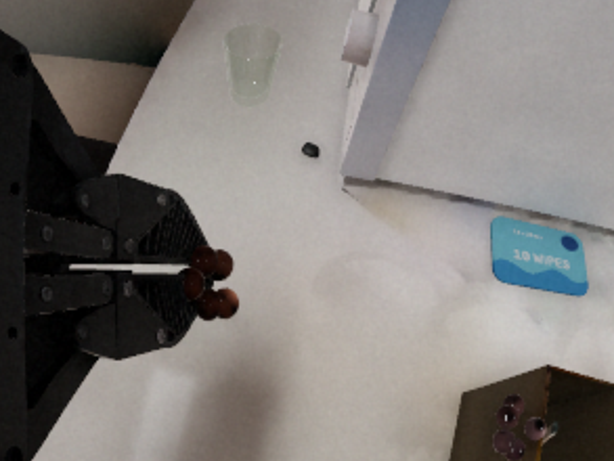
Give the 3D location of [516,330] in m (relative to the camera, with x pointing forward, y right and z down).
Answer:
(0.347, 0.159, 0.076)

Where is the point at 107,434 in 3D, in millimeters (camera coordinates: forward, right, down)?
(279, -130, 126)

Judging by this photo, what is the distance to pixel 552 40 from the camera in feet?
0.797

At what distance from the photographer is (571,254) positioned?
384 mm

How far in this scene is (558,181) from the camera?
1.146 feet

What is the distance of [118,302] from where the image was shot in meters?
0.130

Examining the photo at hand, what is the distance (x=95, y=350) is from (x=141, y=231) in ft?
0.131

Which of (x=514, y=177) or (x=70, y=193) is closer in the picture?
(x=70, y=193)

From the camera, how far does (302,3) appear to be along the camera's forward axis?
0.508 m

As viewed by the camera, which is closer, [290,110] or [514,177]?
[514,177]

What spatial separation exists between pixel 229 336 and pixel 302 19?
1.120ft

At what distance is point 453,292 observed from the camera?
1.171 feet

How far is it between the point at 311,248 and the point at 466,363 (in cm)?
14.0

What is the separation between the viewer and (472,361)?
1.086 ft

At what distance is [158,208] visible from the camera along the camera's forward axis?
15.4 cm

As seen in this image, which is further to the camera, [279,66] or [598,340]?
[279,66]

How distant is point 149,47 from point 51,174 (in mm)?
1429

